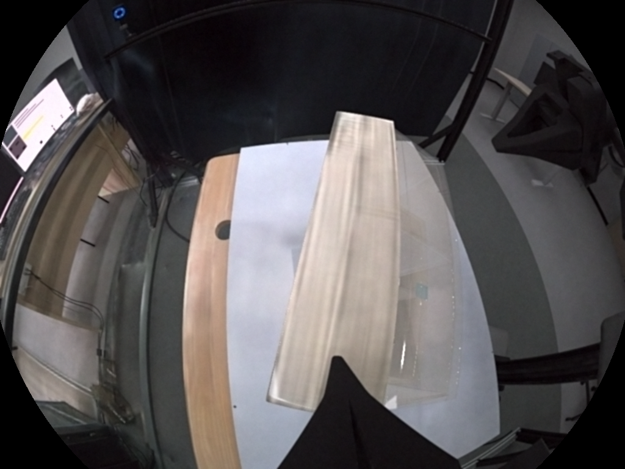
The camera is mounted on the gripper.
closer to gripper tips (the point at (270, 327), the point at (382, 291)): The point at (382, 291).
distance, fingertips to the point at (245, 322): 29 cm.
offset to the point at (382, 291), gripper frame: 3 cm to the right, 2 cm up, 4 cm forward.
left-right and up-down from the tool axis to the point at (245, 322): 13 cm to the left, 15 cm down.
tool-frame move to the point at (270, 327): 8 cm to the left, 16 cm down, 21 cm forward.
